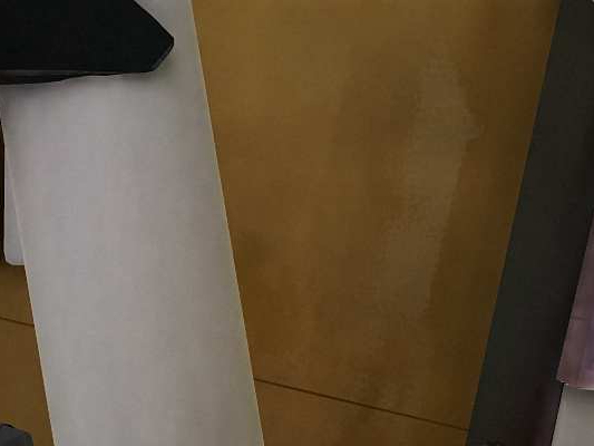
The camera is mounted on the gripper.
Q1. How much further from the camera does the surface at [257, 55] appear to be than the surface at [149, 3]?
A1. 0.227 m farther.

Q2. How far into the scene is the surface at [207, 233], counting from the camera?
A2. I'd estimate 0.204 m.

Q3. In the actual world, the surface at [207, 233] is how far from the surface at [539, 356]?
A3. About 0.220 m, straight-line.

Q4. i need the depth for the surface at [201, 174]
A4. 0.205 m.

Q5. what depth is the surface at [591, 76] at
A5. The depth is 0.374 m.

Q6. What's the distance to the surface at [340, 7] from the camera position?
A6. 0.430 m, roughly.

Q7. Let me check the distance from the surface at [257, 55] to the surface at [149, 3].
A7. About 0.231 m apart.

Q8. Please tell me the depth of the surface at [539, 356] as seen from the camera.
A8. I'd say 0.357 m.

